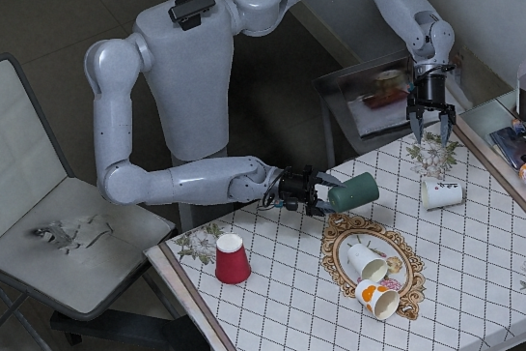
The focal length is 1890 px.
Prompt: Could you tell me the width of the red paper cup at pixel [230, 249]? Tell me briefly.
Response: Looks like 0.07 m.

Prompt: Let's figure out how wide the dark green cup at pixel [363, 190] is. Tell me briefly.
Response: Best guess: 0.07 m.

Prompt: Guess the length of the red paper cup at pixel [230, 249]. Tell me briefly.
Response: Somewhere around 0.13 m.

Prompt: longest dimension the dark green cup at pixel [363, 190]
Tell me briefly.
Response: About 0.12 m, I think.

